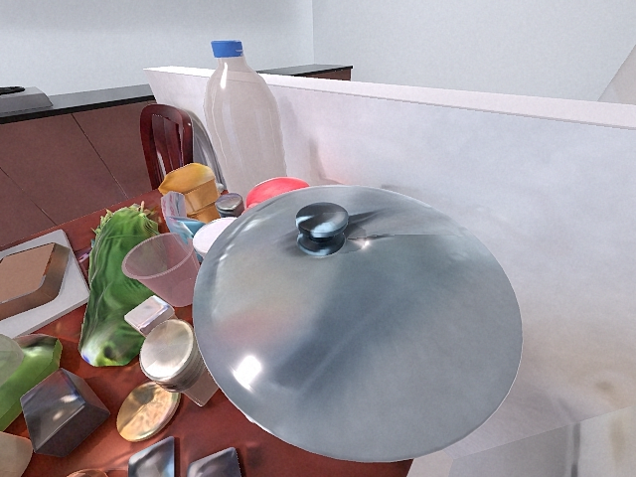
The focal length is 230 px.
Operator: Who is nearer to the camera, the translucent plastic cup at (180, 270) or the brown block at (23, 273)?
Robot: the translucent plastic cup
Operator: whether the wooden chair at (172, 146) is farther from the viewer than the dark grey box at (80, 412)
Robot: yes
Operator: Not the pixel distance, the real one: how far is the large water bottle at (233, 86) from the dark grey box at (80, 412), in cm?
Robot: 46.0 cm
